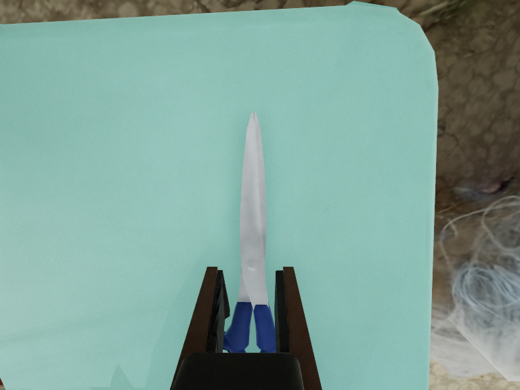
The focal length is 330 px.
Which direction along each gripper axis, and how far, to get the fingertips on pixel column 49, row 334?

left by 0.106 m, down by 0.043 m and forward by 0.010 m

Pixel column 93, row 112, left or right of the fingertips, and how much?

left by 0.065 m

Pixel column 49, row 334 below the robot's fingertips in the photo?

yes

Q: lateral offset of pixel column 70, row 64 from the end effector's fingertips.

left by 0.072 m

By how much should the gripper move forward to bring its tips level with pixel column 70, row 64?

roughly 0.042 m

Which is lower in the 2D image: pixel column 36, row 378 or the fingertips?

pixel column 36, row 378

